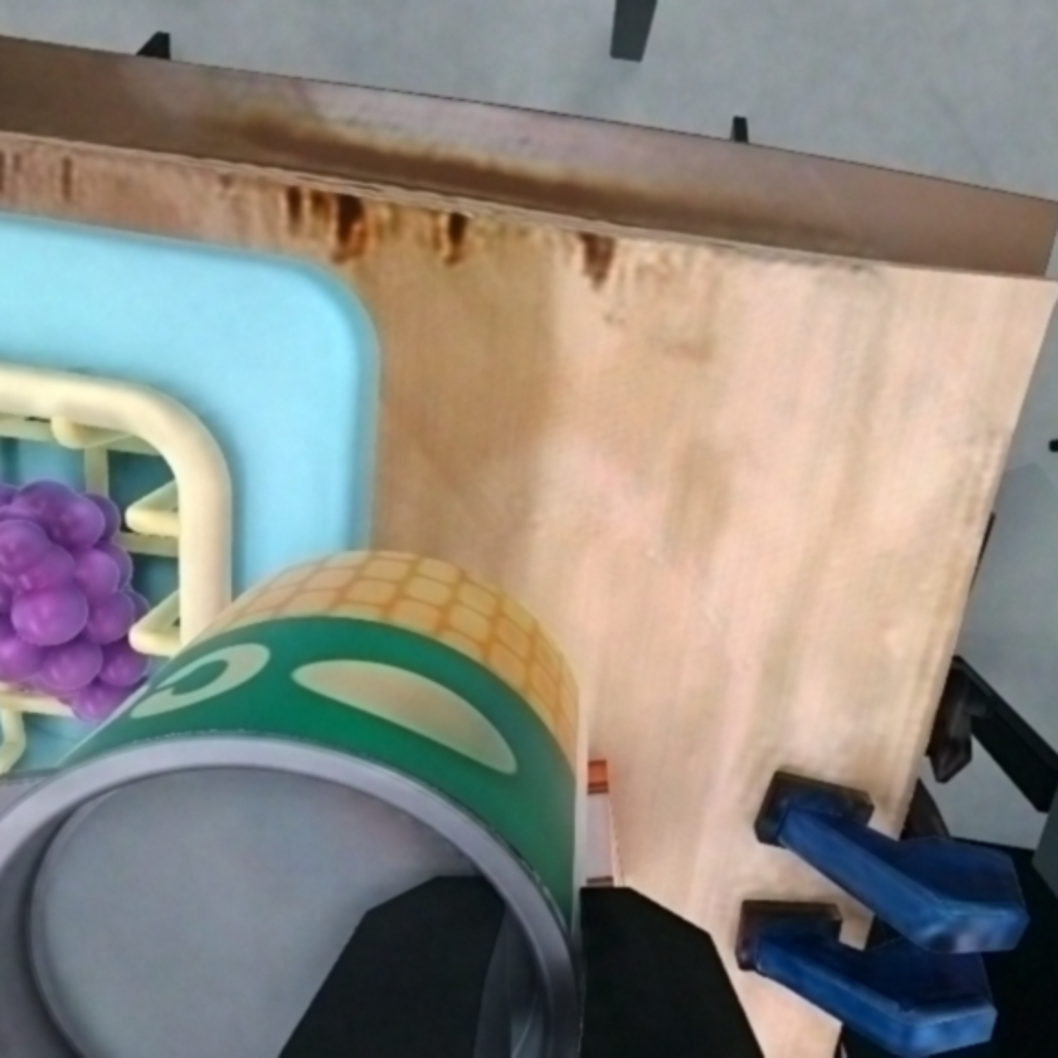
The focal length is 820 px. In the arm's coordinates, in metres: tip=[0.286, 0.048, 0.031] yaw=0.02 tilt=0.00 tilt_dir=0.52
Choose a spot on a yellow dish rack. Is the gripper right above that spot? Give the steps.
Yellow dish rack: at (105, 403)
Spot straight below the gripper: (560, 747)
Offset right in the picture: about -0.080 m
Offset up in the picture: about 0.051 m
Picture right, in the arm's axes = (cos(yaw), sin(yaw)) = (cos(0.02), sin(0.02)) = (1.000, 0.020)
Picture up, in the arm's axes = (-sin(yaw), cos(yaw)) = (-0.020, 1.000)
Move = offset right * picture right + offset up * picture up = -0.080 * (1.000, 0.020) + 0.051 * (-0.020, 1.000) = (-0.081, 0.049) m
Target = tip + move = (0.286, 0.048) + (-0.081, 0.049) = (0.205, 0.097) m
Length of the move = sqrt((-0.081)^2 + 0.049^2) = 0.095 m
Lined up (within 0.02 m)? 0.095 >= 0.02, so no
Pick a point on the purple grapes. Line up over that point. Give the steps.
Purple grapes: at (22, 597)
Spot straight below the gripper: (560, 747)
Offset right in the picture: about -0.113 m
Offset up in the picture: about 0.008 m
Picture right, in the arm's axes = (cos(yaw), sin(yaw)) = (cos(0.02), sin(0.02)) = (1.000, 0.020)
Picture up, in the arm's axes = (-sin(yaw), cos(yaw)) = (-0.020, 1.000)
Move = offset right * picture right + offset up * picture up = -0.113 * (1.000, 0.020) + 0.008 * (-0.020, 1.000) = (-0.113, 0.006) m
Target = tip + move = (0.286, 0.048) + (-0.113, 0.006) = (0.173, 0.054) m
Length of the move = sqrt((-0.113)^2 + 0.006^2) = 0.113 m
Already lined up (within 0.02 m)? 0.113 >= 0.02, so no
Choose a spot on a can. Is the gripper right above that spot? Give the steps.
Can: at (489, 682)
Spot straight below the gripper: (560, 747)
Offset right in the picture: about -0.007 m
Offset up in the picture: about 0.025 m
Picture right, in the arm's axes = (cos(yaw), sin(yaw)) = (cos(0.02), sin(0.02)) = (1.000, 0.020)
Picture up, in the arm's axes = (-sin(yaw), cos(yaw)) = (-0.020, 1.000)
Move = offset right * picture right + offset up * picture up = -0.007 * (1.000, 0.020) + 0.025 * (-0.020, 1.000) = (-0.007, 0.025) m
Target = tip + move = (0.286, 0.048) + (-0.007, 0.025) = (0.279, 0.073) m
Length of the move = sqrt((-0.007)^2 + 0.025^2) = 0.026 m
Lined up (within 0.02 m)? 0.026 >= 0.02, so no
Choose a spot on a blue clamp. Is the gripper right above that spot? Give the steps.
Blue clamp: at (792, 941)
Spot straight below the gripper: (560, 747)
Offset right in the picture: about 0.073 m
Offset up in the picture: about -0.140 m
Picture right, in the arm's axes = (cos(yaw), sin(yaw)) = (cos(0.02), sin(0.02)) = (1.000, 0.020)
Picture up, in the arm's axes = (-sin(yaw), cos(yaw)) = (-0.020, 1.000)
Move = offset right * picture right + offset up * picture up = 0.073 * (1.000, 0.020) + (-0.140) * (-0.020, 1.000) = (0.076, -0.139) m
Target = tip + move = (0.286, 0.048) + (0.076, -0.139) = (0.362, -0.091) m
Length of the move = sqrt(0.076^2 + (-0.139)^2) = 0.158 m
Lined up (within 0.02 m)? 0.158 >= 0.02, so no
